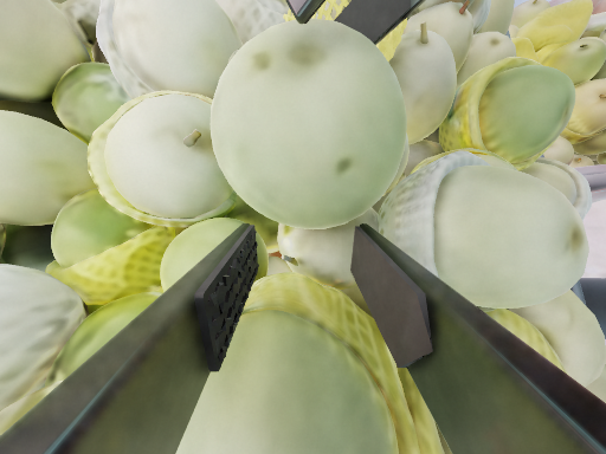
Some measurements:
### Distance from camera to the point at <439, 108> minus distance to the pale green melon at <313, 85>: what is it, in inches? Leave out the unit.
4.4

### What distance separates the point at <100, 207> from the camera, in inches? Leave out the unit.
5.1

### What's the depth to the point at <439, 193>, in inches? Leave out the unit.
3.8

### Out of the point at <79, 206> and the point at <301, 326>, which one is the farther away?
point at <79, 206>

### For this image, determine the depth of the point at <371, 341>. [inches] Leave out the unit.
3.8

### What distance separates the pale green melon at <313, 85> from the point at <79, 206>, in inches? Leave out the unit.
6.9

